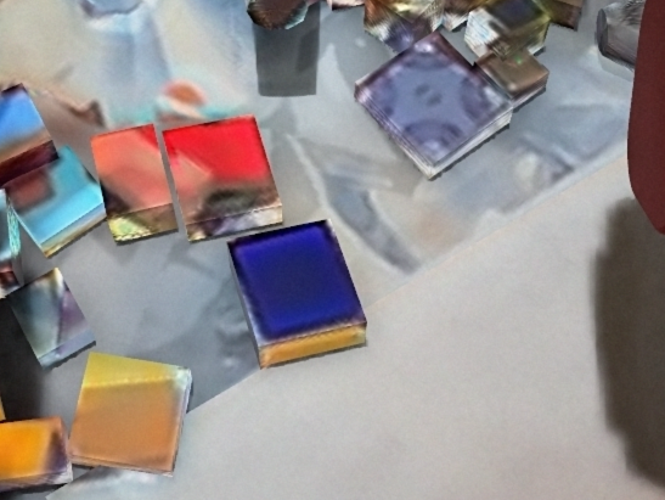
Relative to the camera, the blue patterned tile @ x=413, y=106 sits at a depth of 20.1 cm.
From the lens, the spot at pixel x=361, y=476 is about 16.2 cm away.
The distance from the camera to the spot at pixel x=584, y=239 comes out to 18.8 cm.
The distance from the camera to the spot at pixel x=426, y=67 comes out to 20.6 cm.
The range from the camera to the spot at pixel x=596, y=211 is 19.2 cm.
